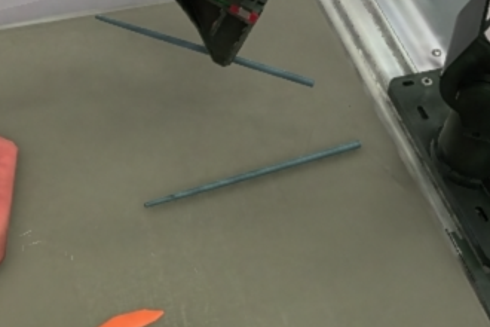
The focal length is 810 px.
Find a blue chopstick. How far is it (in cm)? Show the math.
Pixel: (346, 149)
Opposite edges: (144, 205), (360, 143)
Apparent size = sqrt((360 - 144)^2 + (205 - 143)^2) = 225 px
True size: about 19.5 cm
Depth = focal length * true size / apparent size = 810 * 19.5 / 225 = 70.2 cm
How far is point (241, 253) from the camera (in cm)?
63.5
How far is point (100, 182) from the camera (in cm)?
66.9
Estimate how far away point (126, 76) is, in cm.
73.5
